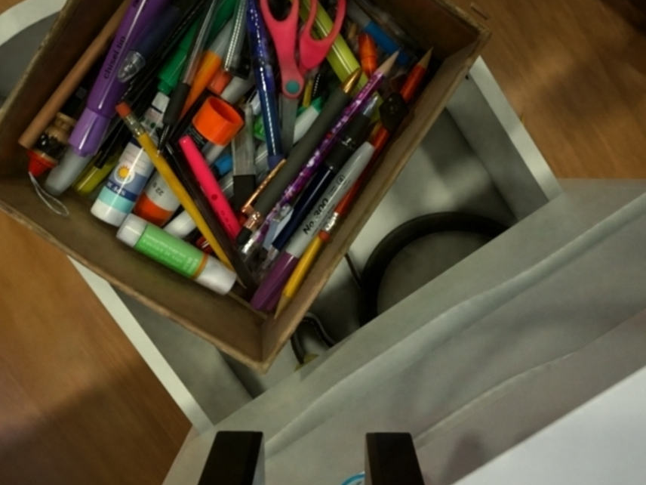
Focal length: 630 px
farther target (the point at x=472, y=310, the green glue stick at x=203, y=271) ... the green glue stick at x=203, y=271
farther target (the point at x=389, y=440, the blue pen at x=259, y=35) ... the blue pen at x=259, y=35
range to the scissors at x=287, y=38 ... 39.0 cm
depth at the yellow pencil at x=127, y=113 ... 36.5 cm
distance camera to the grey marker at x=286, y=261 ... 40.9 cm
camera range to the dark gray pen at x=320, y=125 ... 39.4 cm
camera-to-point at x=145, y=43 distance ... 35.5 cm
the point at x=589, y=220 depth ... 33.9 cm
